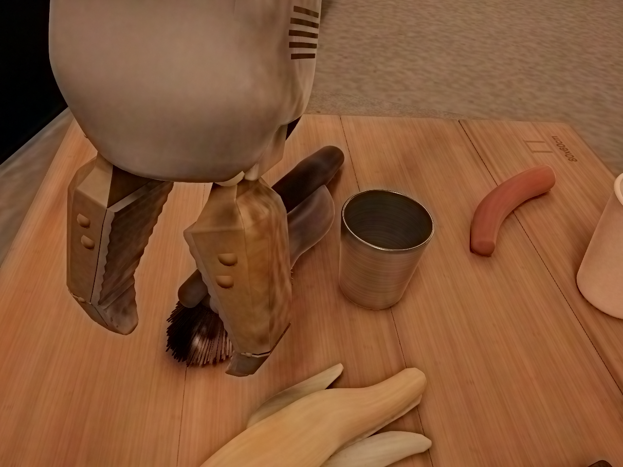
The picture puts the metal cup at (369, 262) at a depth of 34 centimetres.
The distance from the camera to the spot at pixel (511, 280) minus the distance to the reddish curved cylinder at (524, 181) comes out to -6 centimetres.
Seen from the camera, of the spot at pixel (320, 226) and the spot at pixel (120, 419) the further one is the spot at pixel (320, 226).
